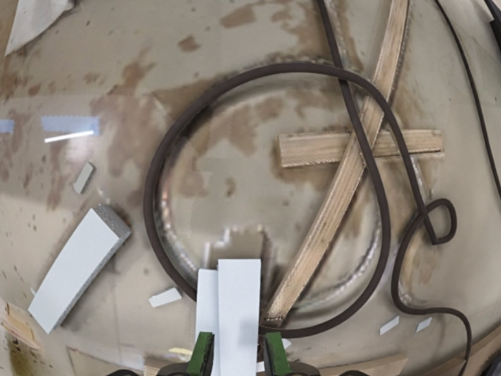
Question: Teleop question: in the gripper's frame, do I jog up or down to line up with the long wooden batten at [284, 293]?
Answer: Up

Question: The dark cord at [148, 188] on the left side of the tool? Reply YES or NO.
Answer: YES

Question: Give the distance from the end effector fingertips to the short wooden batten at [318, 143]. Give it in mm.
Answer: ~138mm

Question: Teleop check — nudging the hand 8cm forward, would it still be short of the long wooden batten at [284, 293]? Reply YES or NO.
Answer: NO

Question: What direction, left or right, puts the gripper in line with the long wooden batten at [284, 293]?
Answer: Right

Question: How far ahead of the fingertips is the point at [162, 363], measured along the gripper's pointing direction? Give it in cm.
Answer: ~4.4cm

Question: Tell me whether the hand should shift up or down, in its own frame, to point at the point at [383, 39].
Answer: Up

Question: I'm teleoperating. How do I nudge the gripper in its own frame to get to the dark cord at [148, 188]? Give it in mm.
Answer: 58mm to the left; 91mm up; 25mm forward

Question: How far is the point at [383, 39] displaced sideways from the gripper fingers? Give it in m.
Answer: 0.127m to the right

